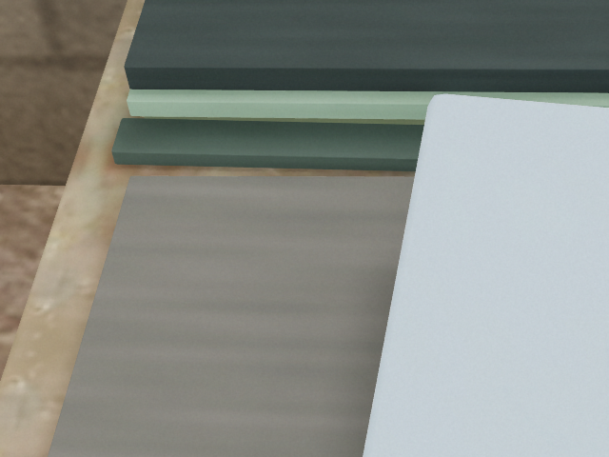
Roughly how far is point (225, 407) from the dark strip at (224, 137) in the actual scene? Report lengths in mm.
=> 141
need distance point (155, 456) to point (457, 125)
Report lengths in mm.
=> 161
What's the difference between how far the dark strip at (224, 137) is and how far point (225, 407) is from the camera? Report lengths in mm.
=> 93
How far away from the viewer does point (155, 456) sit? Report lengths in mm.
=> 535
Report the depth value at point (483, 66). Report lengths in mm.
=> 599
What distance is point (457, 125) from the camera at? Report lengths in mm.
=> 524
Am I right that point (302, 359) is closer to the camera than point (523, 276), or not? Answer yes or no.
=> no
